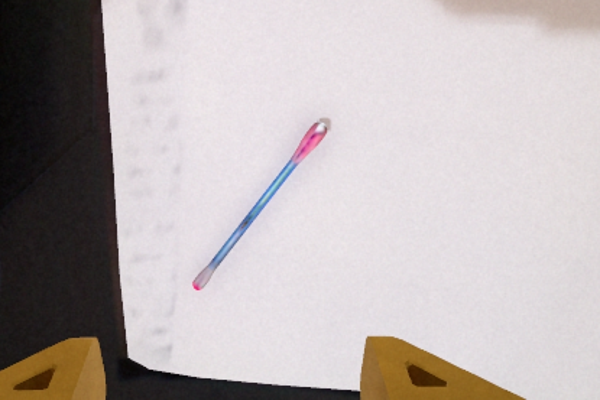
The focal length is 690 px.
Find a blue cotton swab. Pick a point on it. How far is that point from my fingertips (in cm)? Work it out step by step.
Where the fingertips would meet: at (232, 351), depth ≈ 10.8 cm
Blue cotton swab: at (320, 135), depth ≈ 24.7 cm
Ahead = object depth - fingertip depth = 24.7 - 10.8 = 13.9 cm
Right of the fingertips ≈ 3.0 cm
Down from the fingertips ≈ -3.5 cm
Distance = √(ahead² + right² + down²) = √(13.9² + 3.0² + (-3.5)²) = 14.6 cm
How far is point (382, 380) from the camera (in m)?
0.093
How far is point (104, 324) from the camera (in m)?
0.272
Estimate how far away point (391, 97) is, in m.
0.249
